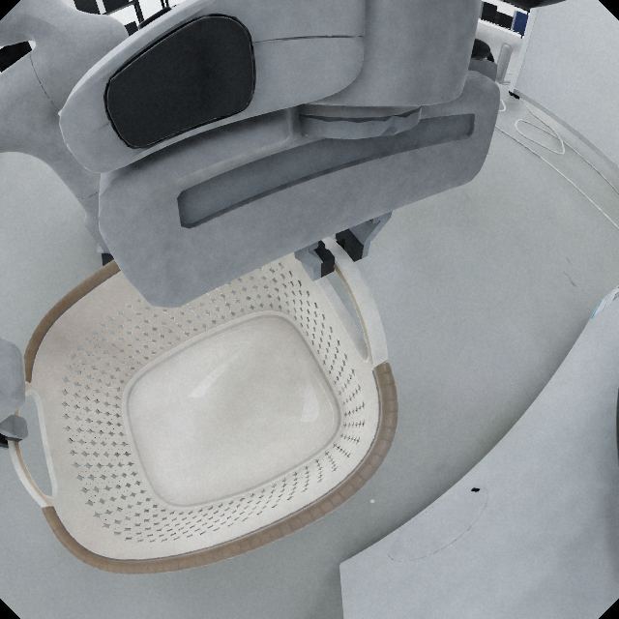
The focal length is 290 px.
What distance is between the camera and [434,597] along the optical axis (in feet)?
0.336

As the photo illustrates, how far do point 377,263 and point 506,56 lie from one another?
1123 mm

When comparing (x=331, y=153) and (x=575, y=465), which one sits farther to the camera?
(x=575, y=465)

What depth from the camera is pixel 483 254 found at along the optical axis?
0.442 m

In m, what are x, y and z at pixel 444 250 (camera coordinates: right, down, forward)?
(0.227, -0.098, 0.448)

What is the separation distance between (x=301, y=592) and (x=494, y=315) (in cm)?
47.5

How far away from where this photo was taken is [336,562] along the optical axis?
258 mm

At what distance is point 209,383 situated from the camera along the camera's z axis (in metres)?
0.307

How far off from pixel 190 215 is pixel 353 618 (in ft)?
0.849

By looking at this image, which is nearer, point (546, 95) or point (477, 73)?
point (477, 73)

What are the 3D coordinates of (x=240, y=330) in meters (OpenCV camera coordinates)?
(-0.082, 0.025, 0.341)

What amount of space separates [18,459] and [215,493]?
201 mm

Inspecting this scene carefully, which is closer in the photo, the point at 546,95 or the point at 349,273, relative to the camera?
the point at 349,273

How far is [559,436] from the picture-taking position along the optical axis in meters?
0.169

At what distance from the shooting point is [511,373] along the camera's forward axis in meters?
0.348

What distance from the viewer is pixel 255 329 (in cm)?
33.9

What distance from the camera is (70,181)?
296 mm
